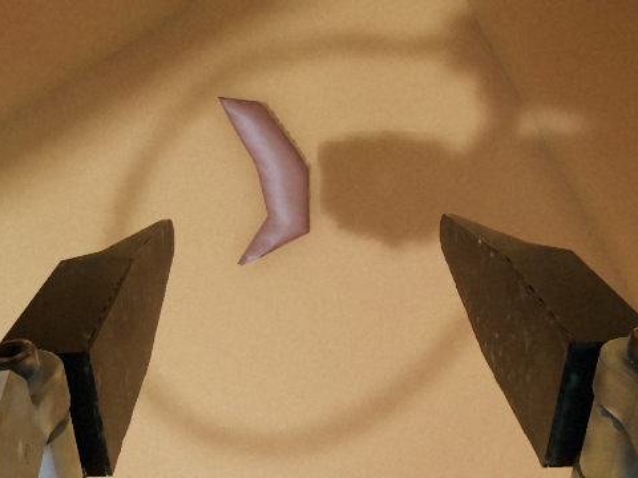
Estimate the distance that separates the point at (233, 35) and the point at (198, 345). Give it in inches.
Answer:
Somewhere around 5.0 in.
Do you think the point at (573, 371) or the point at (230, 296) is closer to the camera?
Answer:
The point at (573, 371) is closer to the camera.
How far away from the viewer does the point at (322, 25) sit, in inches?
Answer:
9.4 in from the camera.
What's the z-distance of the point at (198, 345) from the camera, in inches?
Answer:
About 9.7 in.
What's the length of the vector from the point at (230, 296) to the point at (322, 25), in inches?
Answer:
It comes to 4.5 in.
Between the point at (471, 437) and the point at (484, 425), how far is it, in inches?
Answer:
I'd say 0.3 in.
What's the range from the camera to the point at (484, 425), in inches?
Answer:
10.1 in or so.
